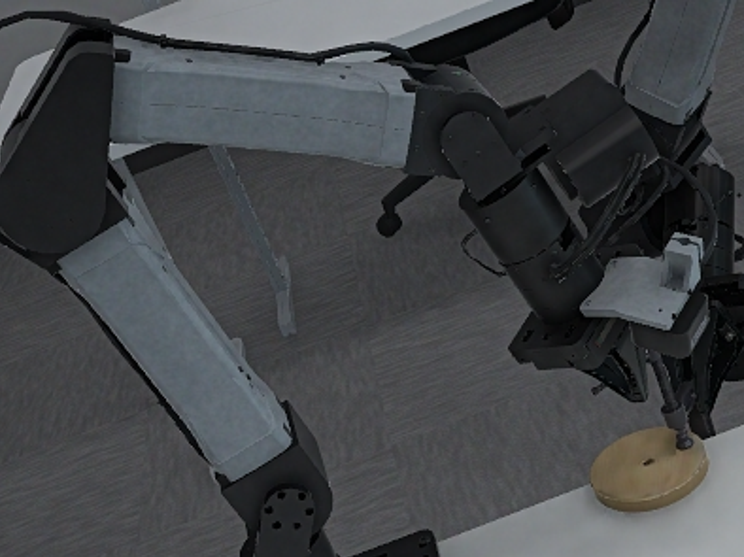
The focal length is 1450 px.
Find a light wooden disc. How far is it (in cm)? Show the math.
Pixel: (635, 484)
Opposite edges: (593, 488), (706, 450)
Size in pixels = sqrt((706 - 593)**2 + (488 - 450)**2) = 119 px
Actual size ~ 8.9 cm
Depth = focal length * actual size / size in pixels = 1450 * 8.9 / 119 = 108.4 cm
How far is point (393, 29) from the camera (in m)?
2.302
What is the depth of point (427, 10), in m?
2.329
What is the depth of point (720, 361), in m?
1.144
